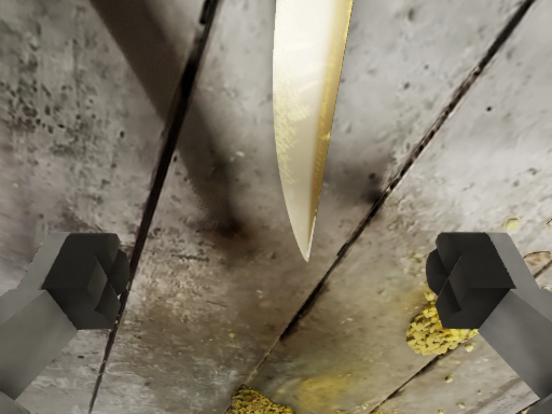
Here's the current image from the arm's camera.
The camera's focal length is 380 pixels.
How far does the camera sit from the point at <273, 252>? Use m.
0.174 metres

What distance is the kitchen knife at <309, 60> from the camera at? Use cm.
12.0 centimetres

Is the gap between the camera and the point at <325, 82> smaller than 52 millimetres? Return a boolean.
false

